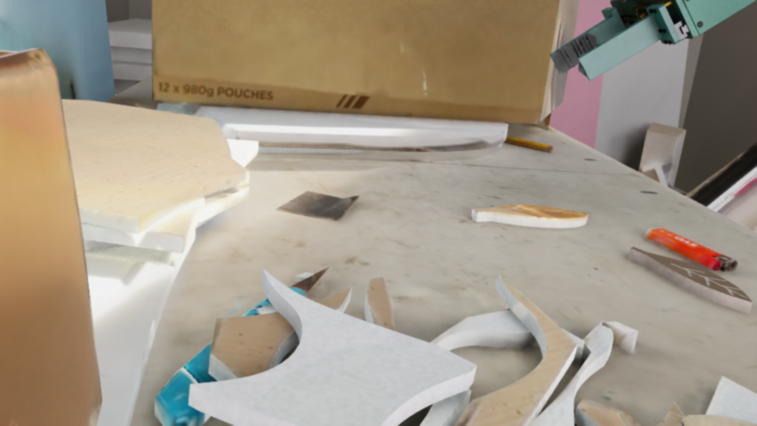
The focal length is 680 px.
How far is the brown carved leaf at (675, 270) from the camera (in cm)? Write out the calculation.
True size ~ 11.1 cm
Edges: (629, 250), (751, 304)
Size in the image = sqrt((751 - 629)**2 + (304 - 250)**2) = 133 px
Depth = focal length * true size / size in the image = 680 * 11.1 / 133 = 56.8 cm
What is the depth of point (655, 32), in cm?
63.4
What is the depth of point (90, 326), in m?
0.21
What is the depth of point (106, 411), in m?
0.28
